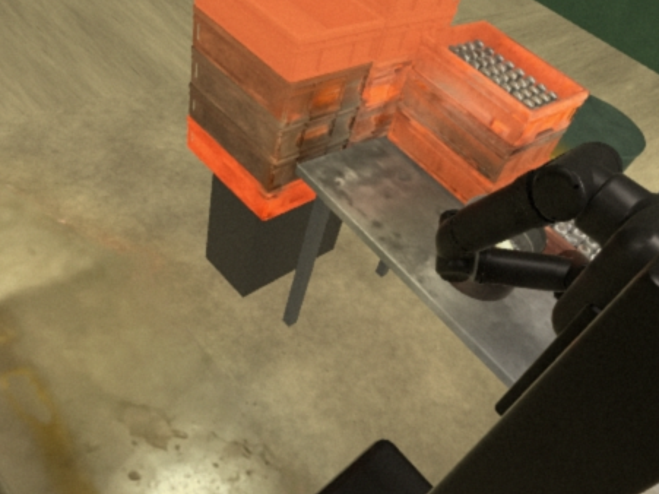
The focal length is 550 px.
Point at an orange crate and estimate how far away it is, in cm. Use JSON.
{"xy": [509, 111], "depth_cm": 140.5}
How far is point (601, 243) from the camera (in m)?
0.79
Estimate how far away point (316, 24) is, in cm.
155.5
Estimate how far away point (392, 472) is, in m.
1.62
